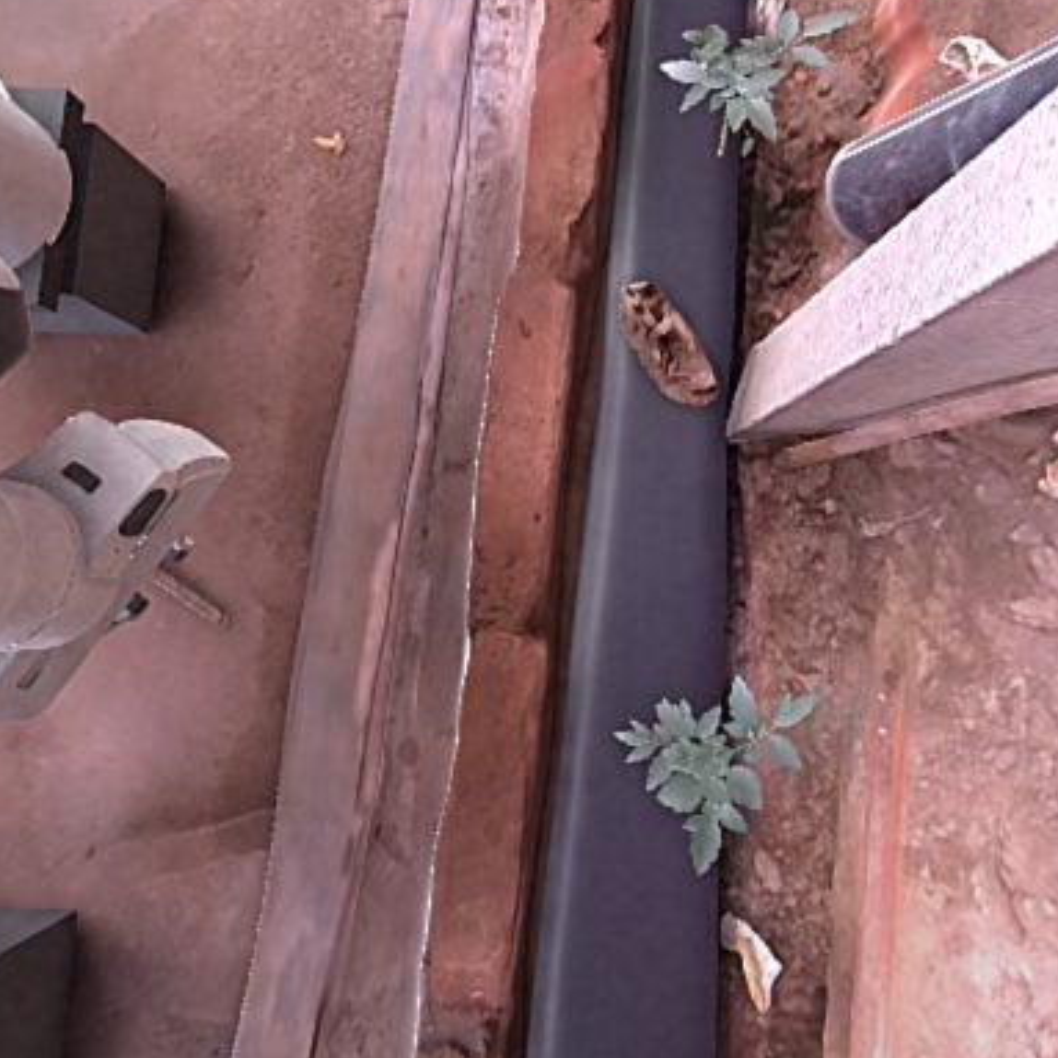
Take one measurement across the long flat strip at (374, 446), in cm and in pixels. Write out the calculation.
True size ≈ 7.8 cm
Opposite edges: (331, 440), (425, 455)
Size in the image = √((425 - 331)² + (455 - 440)²) = 95 px
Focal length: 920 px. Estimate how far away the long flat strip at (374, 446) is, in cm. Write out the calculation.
Depth = focal length × true size / size in the image = 920 × 7.8 / 95 = 75.5 cm
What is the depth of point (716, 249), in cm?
67.9
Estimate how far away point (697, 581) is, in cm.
63.9
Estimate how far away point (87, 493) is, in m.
0.499
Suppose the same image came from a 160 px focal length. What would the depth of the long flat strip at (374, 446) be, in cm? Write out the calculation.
Depth = focal length × true size / size in the image = 160 × 7.8 / 95 = 13.1 cm
